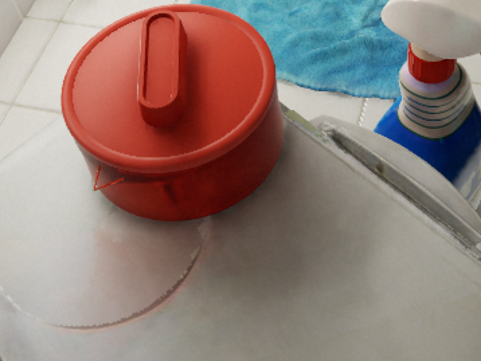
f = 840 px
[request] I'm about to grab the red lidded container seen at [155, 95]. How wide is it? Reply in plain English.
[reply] The red lidded container seen at [155, 95] has a width of 12.2 centimeters.
